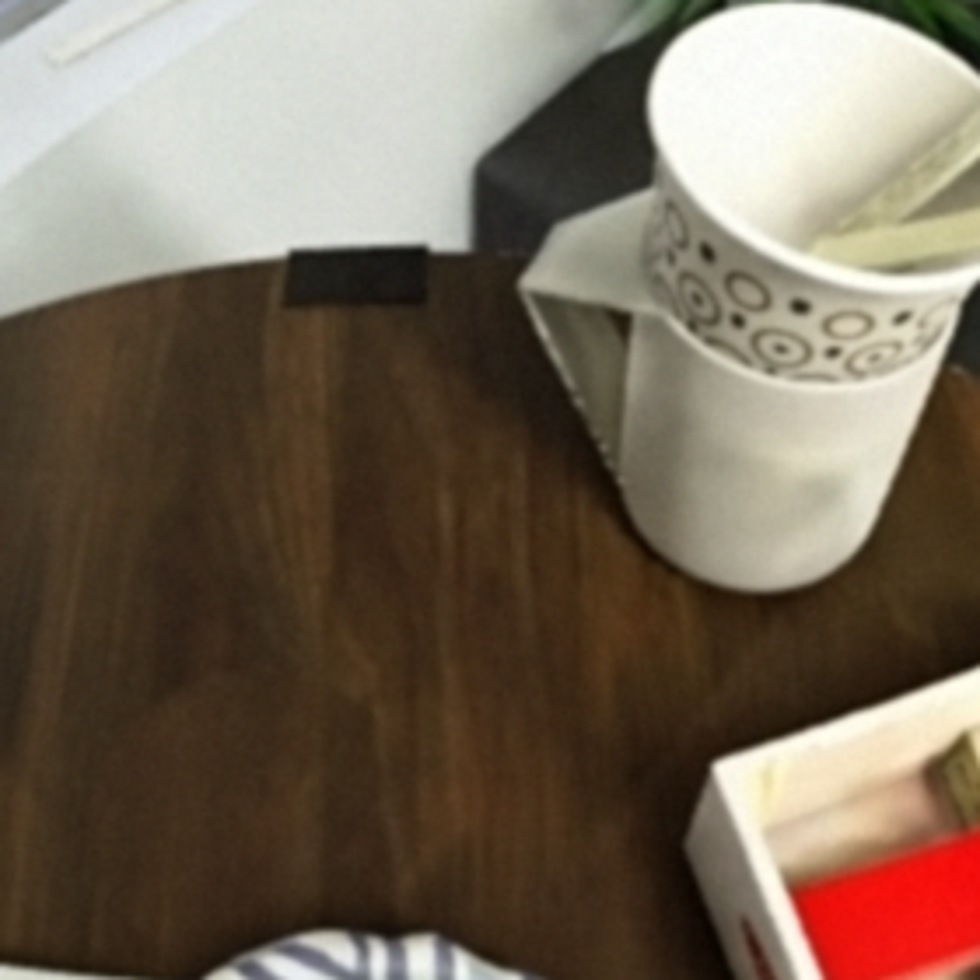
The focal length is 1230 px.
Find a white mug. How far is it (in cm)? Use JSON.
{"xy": [722, 425], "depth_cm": 29.0}
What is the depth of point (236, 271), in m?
0.433
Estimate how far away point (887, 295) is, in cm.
23.8
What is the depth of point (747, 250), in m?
0.241
